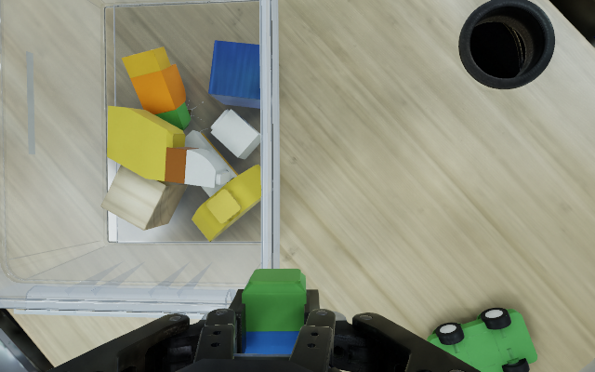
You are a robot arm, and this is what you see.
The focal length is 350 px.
### how much up/down does the arm need to go, in the gripper's own frame, to face the small white block @ column 232, row 127 straight on
Options: up 12 centimeters | down 12 centimeters
up 12 centimeters

### up or down in the picture so the gripper points at the yellow block @ column 143, row 155
Options: up | down
up

### Checking alignment with the small white block @ column 232, row 127: does the arm go left or right?
Options: left | right
left

### Given the gripper's current pointing direction, how far ahead of the fingertips is the yellow block @ column 143, row 155?
Options: 28 centimeters | 13 centimeters
13 centimeters

